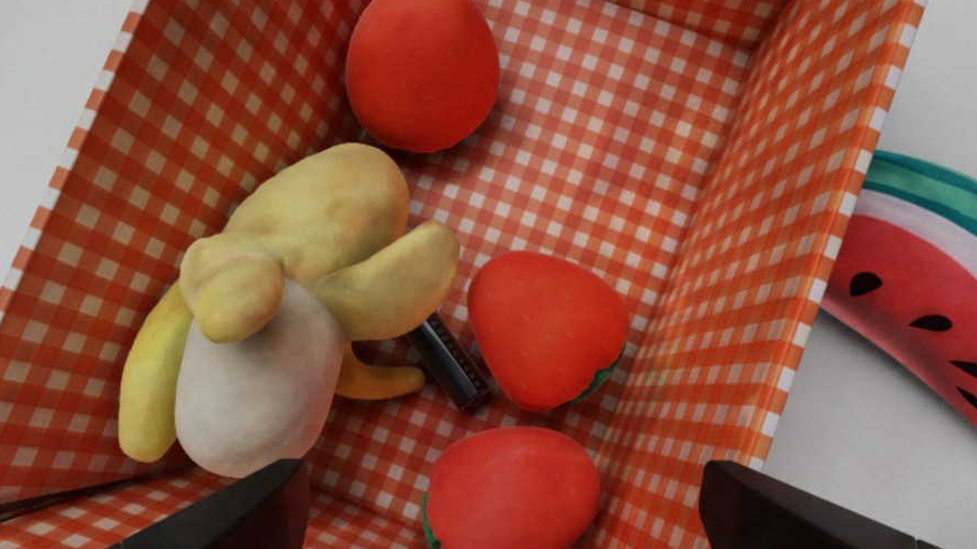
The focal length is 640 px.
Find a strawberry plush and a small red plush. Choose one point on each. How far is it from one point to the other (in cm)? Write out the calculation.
Strawberry plush: at (554, 320), depth ≈ 18.6 cm
Small red plush: at (441, 40), depth ≈ 19.4 cm
Offset across the image ≈ 9.2 cm
Depth offset = 19.4 - 18.6 = 0.8 cm
Distance = sqrt(offset across the image^2 + depth offset^2) = sqrt(9.2^2 + 0.8^2) = 9.2 cm
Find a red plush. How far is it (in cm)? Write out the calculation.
Pixel: (489, 498)
Opposite edges: (427, 540), (591, 458)
Size in the image = sqrt((591 - 427)^2 + (540 - 458)^2) = 183 px
Actual size ≈ 5.6 cm
Depth = focal length * actual size / size in the image = 640 * 5.6 / 183 = 19.6 cm
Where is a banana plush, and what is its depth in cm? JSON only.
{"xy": [265, 316], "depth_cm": 13.3}
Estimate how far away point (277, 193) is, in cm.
18.4
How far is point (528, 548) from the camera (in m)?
0.186
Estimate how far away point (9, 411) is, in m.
0.159
